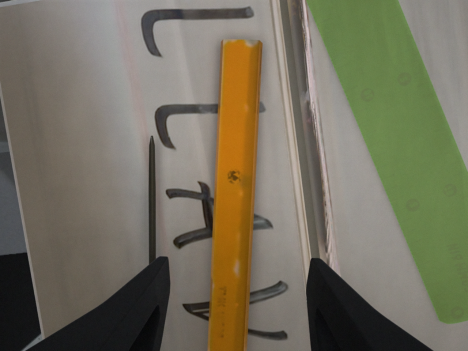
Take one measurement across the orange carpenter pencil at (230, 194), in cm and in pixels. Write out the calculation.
Physical size: about 1.7 cm
Opposite edges: (214, 194), (254, 196)
Apparent size = sqrt((254 - 214)^2 + (196 - 194)^2) = 40 px
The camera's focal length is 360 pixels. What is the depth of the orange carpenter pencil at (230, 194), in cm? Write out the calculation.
Depth = focal length * physical size / apparent size = 360 * 1.7 / 40 = 15.3 cm
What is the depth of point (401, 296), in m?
0.154
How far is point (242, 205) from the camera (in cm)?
14.5
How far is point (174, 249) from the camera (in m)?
0.157
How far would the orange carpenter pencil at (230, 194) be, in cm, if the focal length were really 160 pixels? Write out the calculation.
Depth = focal length * physical size / apparent size = 160 * 1.7 / 40 = 6.8 cm
